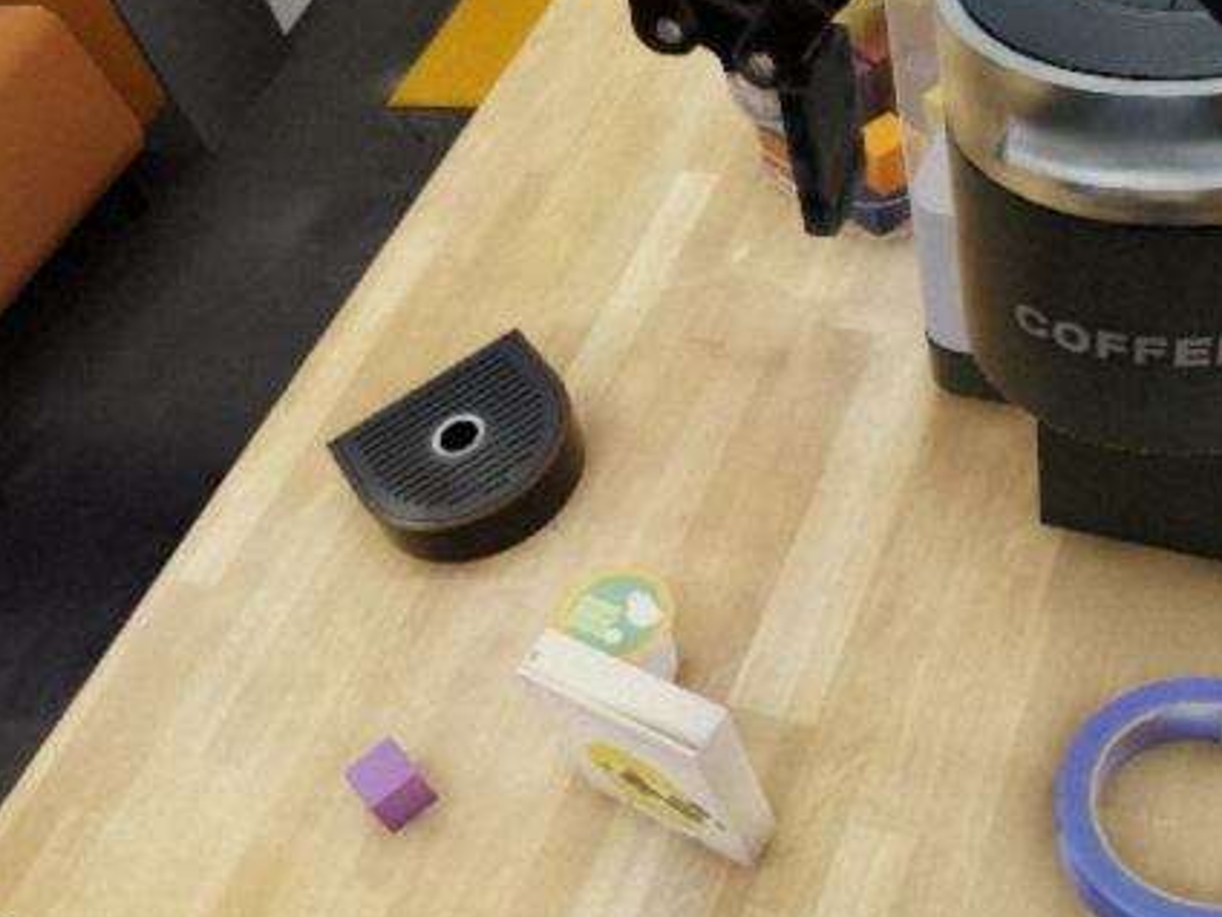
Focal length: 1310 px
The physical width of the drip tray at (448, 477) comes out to 115 mm.
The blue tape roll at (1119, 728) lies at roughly 488 mm from the camera.
